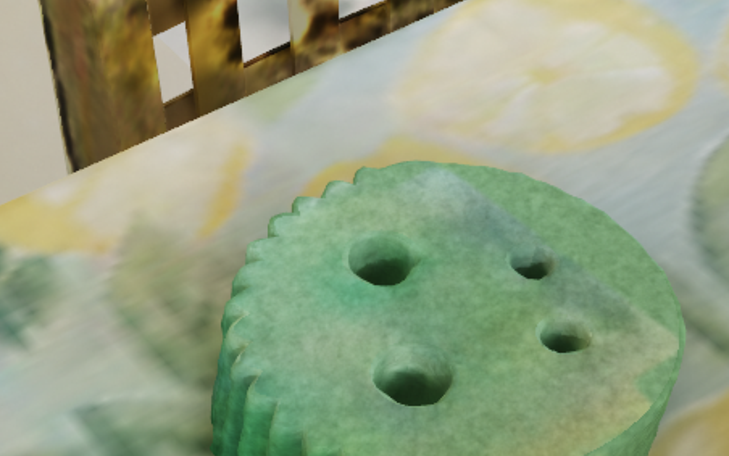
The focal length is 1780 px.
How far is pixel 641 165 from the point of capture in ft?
1.515

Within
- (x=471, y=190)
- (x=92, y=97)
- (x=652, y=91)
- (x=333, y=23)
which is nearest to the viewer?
(x=471, y=190)

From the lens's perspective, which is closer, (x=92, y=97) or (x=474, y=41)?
(x=474, y=41)

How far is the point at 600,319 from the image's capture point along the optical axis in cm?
37.0

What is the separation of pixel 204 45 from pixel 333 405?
0.399 meters

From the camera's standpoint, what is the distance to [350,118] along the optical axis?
47.1 centimetres

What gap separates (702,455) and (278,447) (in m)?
0.101

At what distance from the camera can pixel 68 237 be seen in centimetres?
43.4

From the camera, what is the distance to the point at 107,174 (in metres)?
0.452

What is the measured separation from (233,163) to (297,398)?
0.392 ft

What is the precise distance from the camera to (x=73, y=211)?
1.448ft

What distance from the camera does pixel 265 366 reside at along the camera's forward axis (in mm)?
356

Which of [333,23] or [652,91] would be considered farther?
[333,23]

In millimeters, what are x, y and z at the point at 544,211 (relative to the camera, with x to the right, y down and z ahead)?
(40, -3, 393)

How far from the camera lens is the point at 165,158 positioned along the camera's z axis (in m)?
0.457

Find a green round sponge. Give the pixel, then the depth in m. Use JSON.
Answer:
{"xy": [520, 410], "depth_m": 0.351}

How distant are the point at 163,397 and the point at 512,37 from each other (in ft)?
0.528

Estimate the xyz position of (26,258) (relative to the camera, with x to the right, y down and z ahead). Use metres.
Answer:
(-0.082, 0.007, 0.429)
